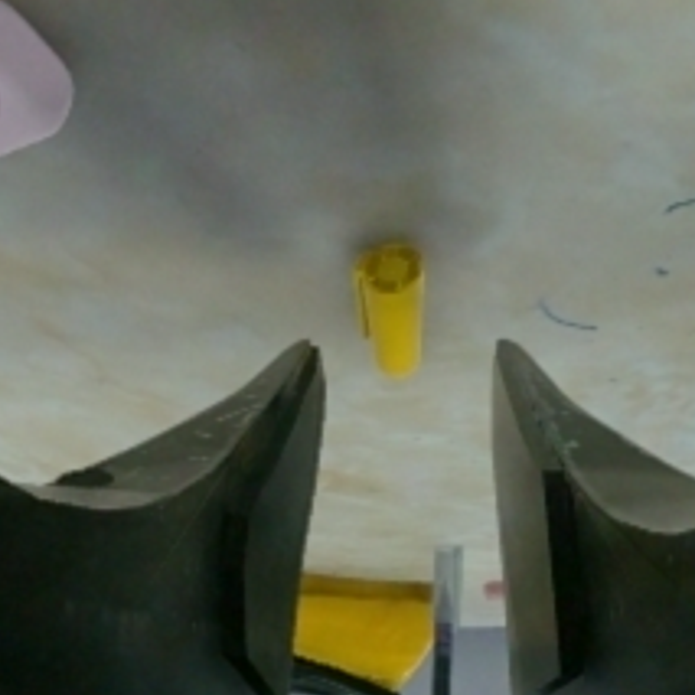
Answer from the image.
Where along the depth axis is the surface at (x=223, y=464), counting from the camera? ~88 millimetres
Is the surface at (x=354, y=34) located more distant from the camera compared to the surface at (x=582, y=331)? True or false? False
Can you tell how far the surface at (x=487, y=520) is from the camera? ~351 millimetres
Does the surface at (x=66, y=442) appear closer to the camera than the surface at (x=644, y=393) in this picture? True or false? False
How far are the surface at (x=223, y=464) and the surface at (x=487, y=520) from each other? ~282 millimetres
